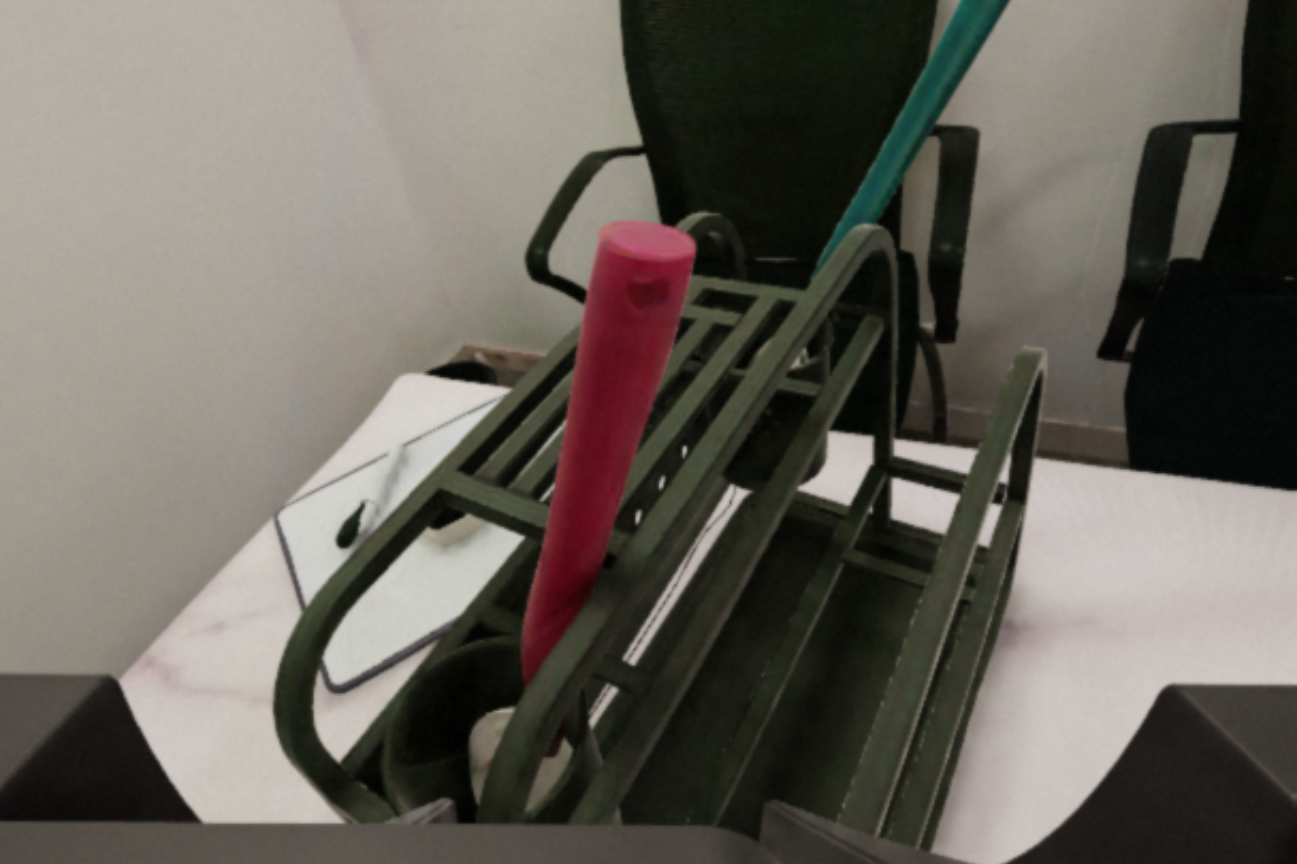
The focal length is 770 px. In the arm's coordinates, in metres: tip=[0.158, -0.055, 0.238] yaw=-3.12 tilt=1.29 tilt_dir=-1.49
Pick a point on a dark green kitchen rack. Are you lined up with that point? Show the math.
Dark green kitchen rack: at (858, 619)
Spot straight below the gripper: below the picture
Error right in the picture ≈ 0.105 m
Error up in the picture ≈ 0.232 m
Picture right, in the arm's axes = (cos(yaw), sin(yaw)) = (cos(-3.12), sin(-3.12)) = (-1.000, -0.022)
Picture up, in the arm's axes = (-sin(yaw), cos(yaw)) = (0.022, -1.000)
Move = error right × picture right + error up × picture up = 0.105 × (-1.000, -0.022) + 0.232 × (0.022, -1.000) = (-0.100, -0.234) m
Goal = tip + move = (0.158, -0.055) + (-0.100, -0.234) = (0.058, -0.289) m
Distance to move = √((-0.100)² + (-0.234)²) = 0.254 m
Lined up (within 0.02 m)? 0.254 ≥ 0.02, so no
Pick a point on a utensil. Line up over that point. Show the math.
Utensil: at (630, 348)
Spot straight below the gripper: below the picture
Error right in the picture ≈ 0.015 m
Error up in the picture ≈ 0.089 m
Picture right, in the arm's axes = (cos(yaw), sin(yaw)) = (cos(-3.12), sin(-3.12)) = (-1.000, -0.022)
Picture up, in the arm's axes = (-sin(yaw), cos(yaw)) = (0.022, -1.000)
Move = error right × picture right + error up × picture up = 0.015 × (-1.000, -0.022) + 0.089 × (0.022, -1.000) = (-0.013, -0.089) m
Goal = tip + move = (0.158, -0.055) + (-0.013, -0.089) = (0.145, -0.144) m
Distance to move = √((-0.013)² + (-0.089)²) = 0.090 m
Lined up to begin with (within 0.02 m)? 0.090 ≥ 0.02, so no
